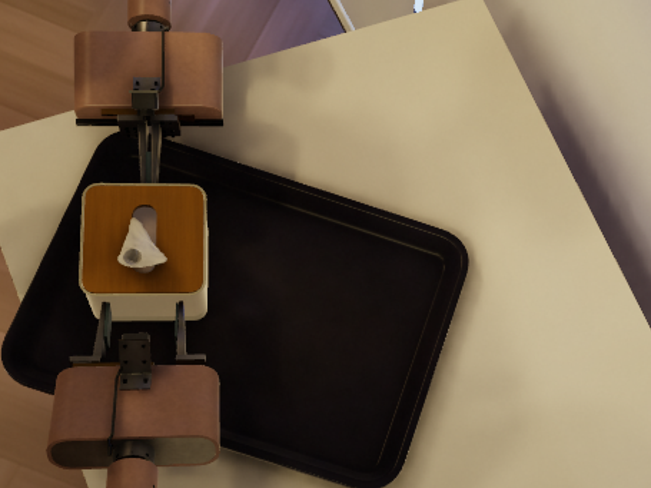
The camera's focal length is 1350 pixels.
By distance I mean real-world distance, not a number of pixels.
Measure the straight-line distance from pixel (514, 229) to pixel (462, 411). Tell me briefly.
distance from pixel (514, 229) to pixel (462, 411) is roughly 22 cm
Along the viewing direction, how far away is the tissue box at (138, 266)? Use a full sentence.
From where the picture was taken, the tissue box at (138, 266) is about 132 cm away.
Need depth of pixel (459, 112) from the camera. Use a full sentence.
From the viewpoint of this photo, pixel (459, 112) is 154 cm away.
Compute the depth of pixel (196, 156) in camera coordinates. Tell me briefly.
Pixel (196, 156) sits 148 cm from the camera.
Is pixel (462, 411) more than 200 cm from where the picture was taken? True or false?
false
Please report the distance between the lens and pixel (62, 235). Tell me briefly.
The photo places pixel (62, 235) at a depth of 144 cm.
